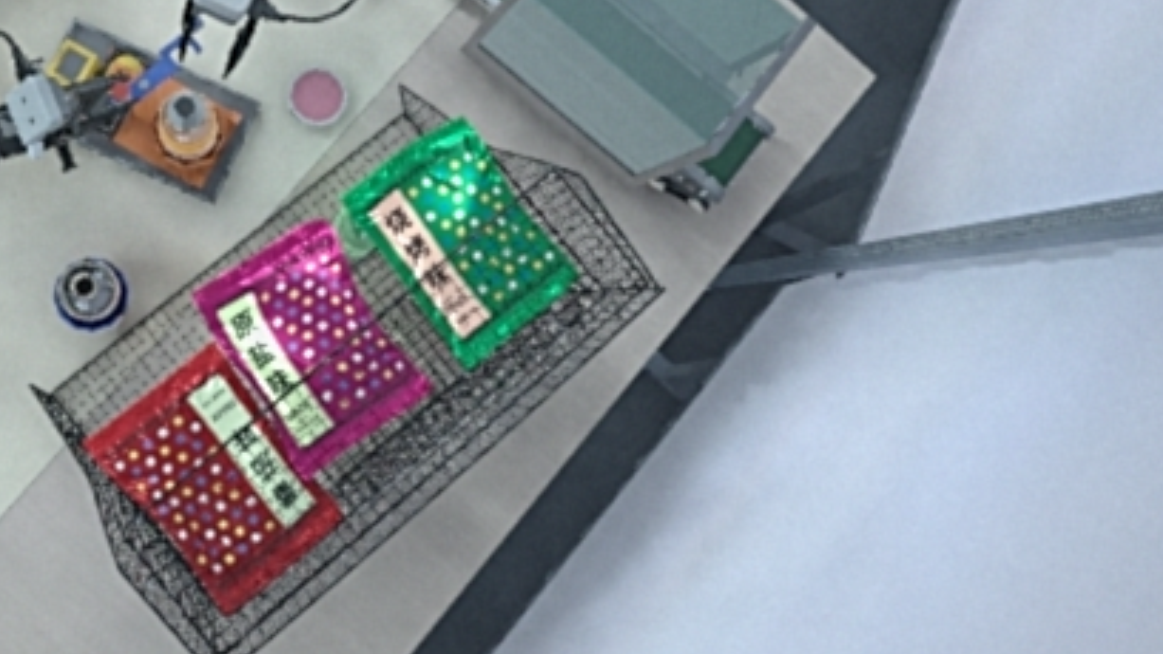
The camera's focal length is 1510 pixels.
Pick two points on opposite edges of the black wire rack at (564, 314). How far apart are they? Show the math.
Real span ≈ 52.4 cm
Edges: (108, 548), (559, 166)
Span in the image = √((559 − 108)² + (548 − 166)²) = 591 px
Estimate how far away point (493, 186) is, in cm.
146.4
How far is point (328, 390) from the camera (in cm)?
138.2
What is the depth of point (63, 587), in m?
1.579
